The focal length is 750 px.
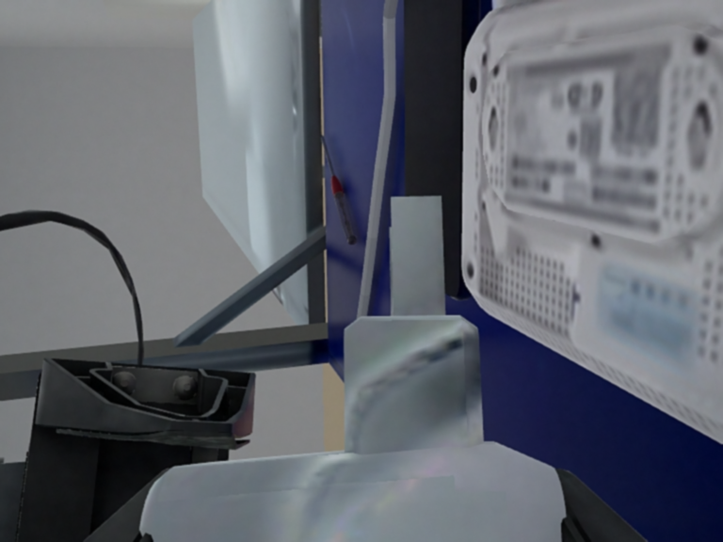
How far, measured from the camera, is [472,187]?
0.29m

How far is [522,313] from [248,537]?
0.629ft

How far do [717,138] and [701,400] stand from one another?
0.201 ft

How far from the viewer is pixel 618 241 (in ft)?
0.67

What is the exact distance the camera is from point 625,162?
0.19 m

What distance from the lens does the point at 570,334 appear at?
0.23 meters

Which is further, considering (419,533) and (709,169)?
(709,169)

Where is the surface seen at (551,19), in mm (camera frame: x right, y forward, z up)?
(58, 228, 77)

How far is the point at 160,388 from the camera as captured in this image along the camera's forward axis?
0.24 meters

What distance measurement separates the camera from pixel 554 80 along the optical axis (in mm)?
222

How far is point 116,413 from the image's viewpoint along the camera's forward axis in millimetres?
190

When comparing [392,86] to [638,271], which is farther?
[392,86]

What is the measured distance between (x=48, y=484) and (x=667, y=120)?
201mm

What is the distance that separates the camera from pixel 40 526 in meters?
0.22

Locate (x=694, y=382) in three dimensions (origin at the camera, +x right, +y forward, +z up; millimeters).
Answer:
(80, 179, -27)

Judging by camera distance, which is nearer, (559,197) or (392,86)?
(559,197)

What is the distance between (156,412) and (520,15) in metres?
0.17
